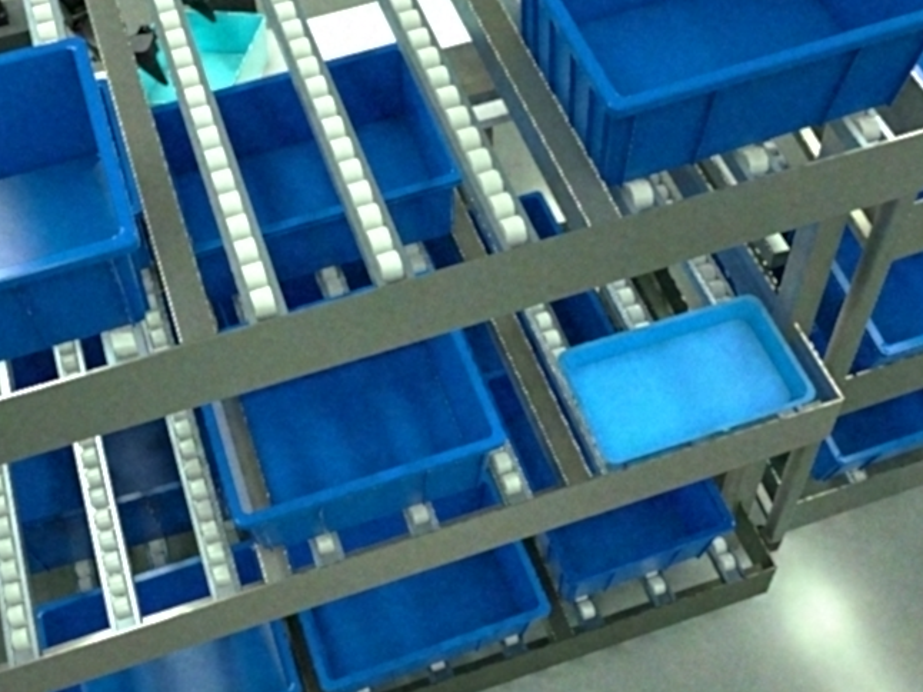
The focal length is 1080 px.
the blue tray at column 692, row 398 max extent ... 0.33 meters
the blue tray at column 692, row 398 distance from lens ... 1.61 meters
